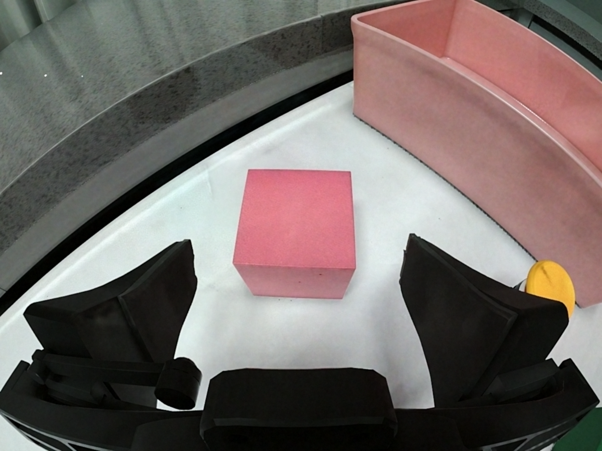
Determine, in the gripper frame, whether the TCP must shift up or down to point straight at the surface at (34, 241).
To aim directly at the surface at (34, 241), the end effector must shift, in its own frame, down.
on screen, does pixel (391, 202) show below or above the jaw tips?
Pixel (391, 202) appears above the jaw tips in the photo.
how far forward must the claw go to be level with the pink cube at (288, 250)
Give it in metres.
I'd say 0.02 metres.
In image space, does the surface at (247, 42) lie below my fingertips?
No.
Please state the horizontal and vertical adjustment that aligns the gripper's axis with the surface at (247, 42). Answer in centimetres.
The gripper should go 3 centimetres left and 10 centimetres up.
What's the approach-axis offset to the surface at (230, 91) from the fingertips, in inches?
About 5 inches along the axis.
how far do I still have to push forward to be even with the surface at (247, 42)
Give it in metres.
I'd say 0.12 metres.
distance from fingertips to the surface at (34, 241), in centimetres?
It's 23 centimetres.
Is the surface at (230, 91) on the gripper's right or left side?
Looks like left.
